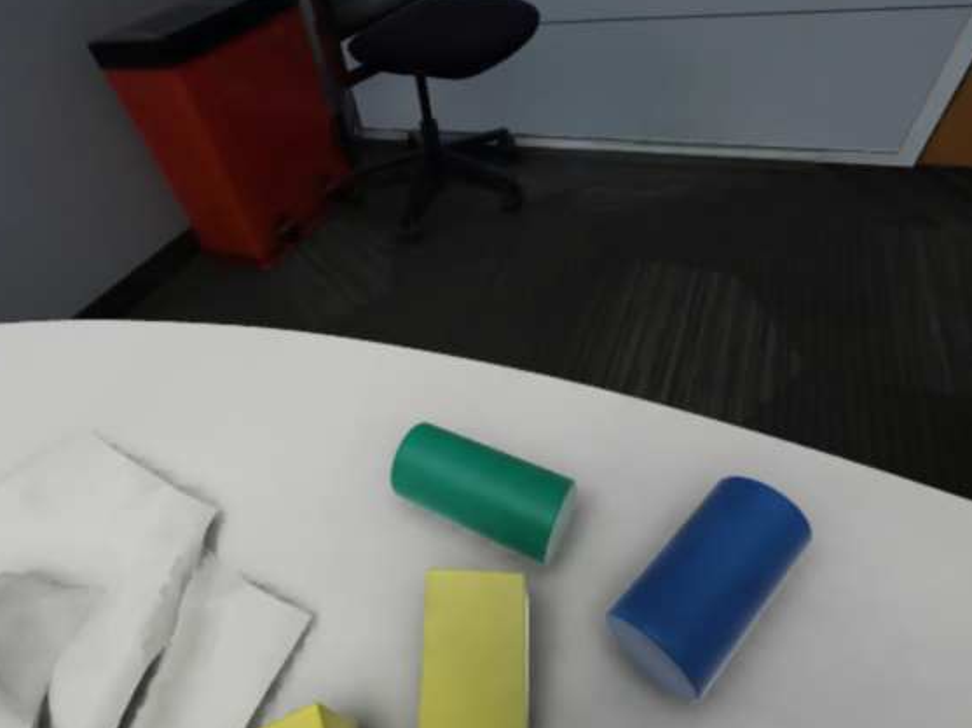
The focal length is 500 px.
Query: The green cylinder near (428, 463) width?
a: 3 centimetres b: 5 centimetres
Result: a
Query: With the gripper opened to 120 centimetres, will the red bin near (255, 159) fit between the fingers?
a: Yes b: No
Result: a
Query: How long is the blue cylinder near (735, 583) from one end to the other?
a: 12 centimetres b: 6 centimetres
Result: b
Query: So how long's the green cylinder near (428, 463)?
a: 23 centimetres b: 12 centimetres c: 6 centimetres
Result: c
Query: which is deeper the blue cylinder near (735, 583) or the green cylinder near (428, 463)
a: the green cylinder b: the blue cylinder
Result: a
